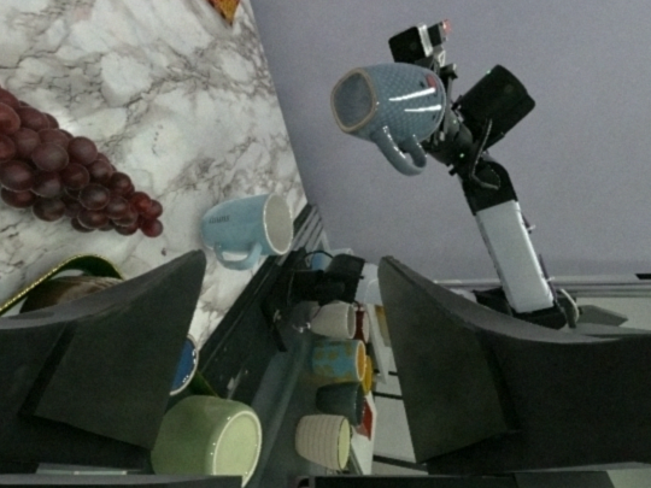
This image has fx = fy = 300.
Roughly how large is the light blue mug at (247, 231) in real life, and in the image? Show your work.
Actual size ~ 12.4 cm
Edge pixels: (206, 245), (291, 217)
Apparent size = sqrt((291 - 206)**2 + (245 - 217)**2) = 89 px
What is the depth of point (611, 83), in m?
0.56
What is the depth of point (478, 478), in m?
0.06
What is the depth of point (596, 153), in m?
0.63
